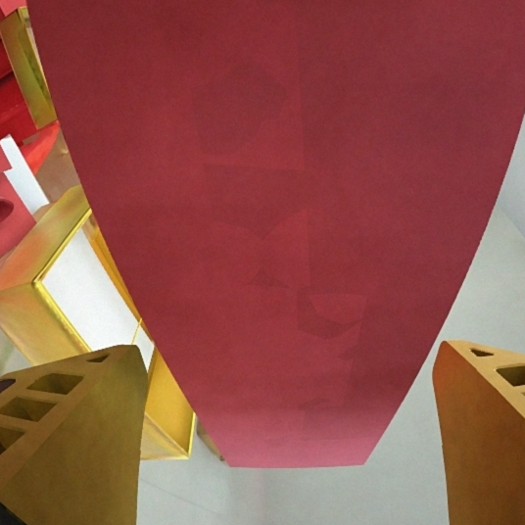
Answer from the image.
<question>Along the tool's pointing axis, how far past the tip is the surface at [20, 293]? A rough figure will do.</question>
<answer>5 cm from the fingertips.</answer>
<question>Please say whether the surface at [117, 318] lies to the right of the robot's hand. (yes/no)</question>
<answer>no</answer>
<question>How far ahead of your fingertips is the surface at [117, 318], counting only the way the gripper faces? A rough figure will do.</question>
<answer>15 cm or so.</answer>
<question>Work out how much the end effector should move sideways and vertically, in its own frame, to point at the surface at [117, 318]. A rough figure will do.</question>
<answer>Move the gripper 14 cm to the left and 11 cm down.</answer>
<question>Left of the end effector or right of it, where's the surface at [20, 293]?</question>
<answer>From what I can see, left.</answer>
